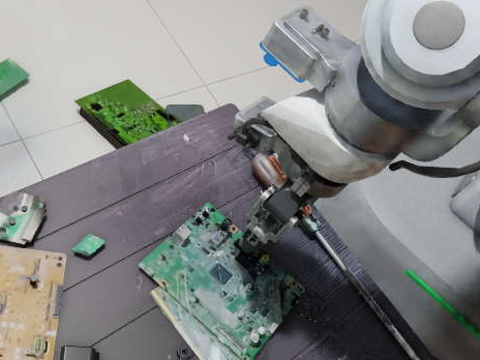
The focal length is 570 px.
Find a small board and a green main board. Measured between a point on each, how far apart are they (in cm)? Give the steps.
Small board: pixel (16, 210), depth: about 58.0 cm
Green main board: pixel (221, 288), depth: about 61.2 cm
Offset in the image plane: about 22.4 cm
Depth offset = 61.2 - 58.0 = 3.2 cm
Distance = sqrt(offset in the image plane^2 + depth offset^2) = sqrt(22.4^2 + 3.2^2) = 22.6 cm
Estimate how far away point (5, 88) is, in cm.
108.0
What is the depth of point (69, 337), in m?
0.541
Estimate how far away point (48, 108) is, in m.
1.113
